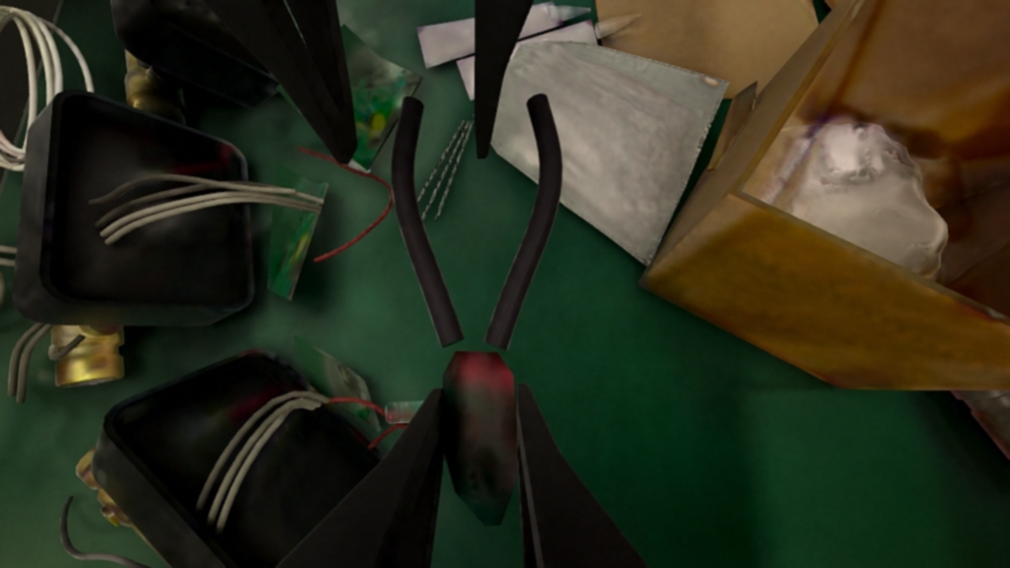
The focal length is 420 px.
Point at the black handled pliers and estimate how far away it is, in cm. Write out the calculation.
Position in the image: (489, 478)
Edges: (479, 352), (481, 522)
Size in pixels = sqrt((481 - 479)^2 + (522 - 352)^2) = 170 px
Actual size ≈ 4.8 cm
Distance from the camera = focal length * actual size / size in pixels = 420 * 4.8 / 170 = 11.9 cm
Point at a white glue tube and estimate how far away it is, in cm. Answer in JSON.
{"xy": [435, 38], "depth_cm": 33.3}
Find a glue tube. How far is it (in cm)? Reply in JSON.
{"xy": [604, 27], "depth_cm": 32.6}
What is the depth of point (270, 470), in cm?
23.4
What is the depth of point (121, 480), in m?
0.194
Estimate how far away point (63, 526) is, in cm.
23.3
